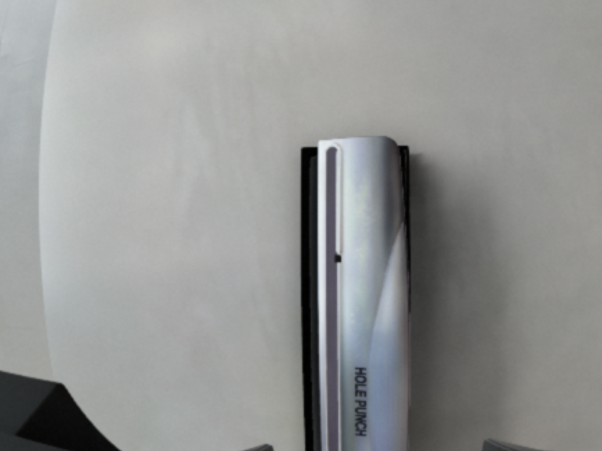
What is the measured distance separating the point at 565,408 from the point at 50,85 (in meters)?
0.403

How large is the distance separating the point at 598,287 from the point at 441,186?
0.366 feet

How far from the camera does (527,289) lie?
23.0 cm

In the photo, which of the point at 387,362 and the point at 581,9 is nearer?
the point at 387,362

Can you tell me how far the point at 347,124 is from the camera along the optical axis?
251 millimetres

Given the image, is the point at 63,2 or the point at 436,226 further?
the point at 63,2

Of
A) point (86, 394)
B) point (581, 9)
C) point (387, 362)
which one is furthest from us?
point (86, 394)

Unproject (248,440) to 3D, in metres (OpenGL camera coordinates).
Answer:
(-0.034, -0.130, -0.257)

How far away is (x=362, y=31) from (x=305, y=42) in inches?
1.35

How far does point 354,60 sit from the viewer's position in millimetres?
251

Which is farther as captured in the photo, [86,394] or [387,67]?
[86,394]

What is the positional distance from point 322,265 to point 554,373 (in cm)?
15.0

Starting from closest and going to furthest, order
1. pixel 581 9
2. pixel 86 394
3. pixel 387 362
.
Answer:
pixel 387 362 < pixel 581 9 < pixel 86 394

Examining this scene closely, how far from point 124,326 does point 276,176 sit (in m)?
0.136

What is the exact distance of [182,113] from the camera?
26.9 cm

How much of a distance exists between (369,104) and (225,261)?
0.397 ft

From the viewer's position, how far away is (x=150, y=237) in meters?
0.271

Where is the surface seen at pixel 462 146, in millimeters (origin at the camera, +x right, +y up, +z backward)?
(89, 44, -239)

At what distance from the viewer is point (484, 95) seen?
237 millimetres

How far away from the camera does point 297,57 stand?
0.257 m

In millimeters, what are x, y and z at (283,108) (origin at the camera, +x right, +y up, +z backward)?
(-11, 67, -258)

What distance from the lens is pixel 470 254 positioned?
23.7 cm

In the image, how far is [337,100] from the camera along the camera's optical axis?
0.828 ft
